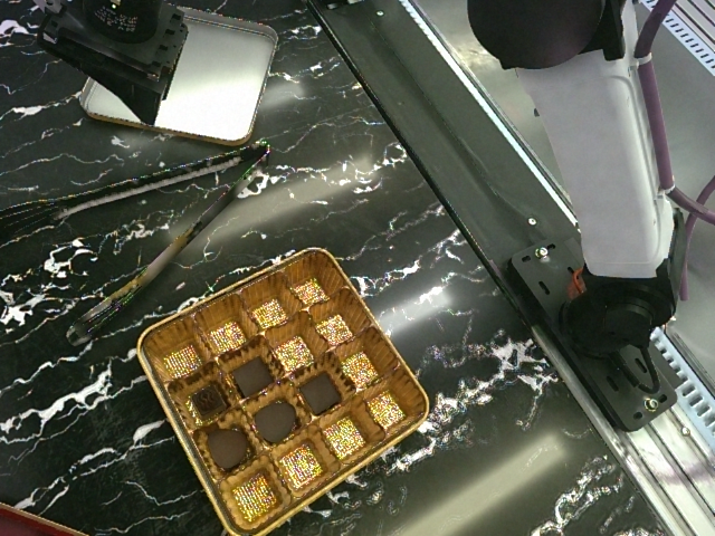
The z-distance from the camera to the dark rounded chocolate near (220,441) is 42.5 centimeters.
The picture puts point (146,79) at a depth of 46.0 centimeters.
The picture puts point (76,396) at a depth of 44.9 centimeters.
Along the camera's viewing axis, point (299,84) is 63.7 centimeters out.
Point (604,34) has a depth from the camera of 26.0 centimeters.
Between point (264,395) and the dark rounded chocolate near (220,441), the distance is 5.0 centimeters.
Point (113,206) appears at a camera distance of 53.1 centimeters.
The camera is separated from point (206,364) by 42.3 centimeters.
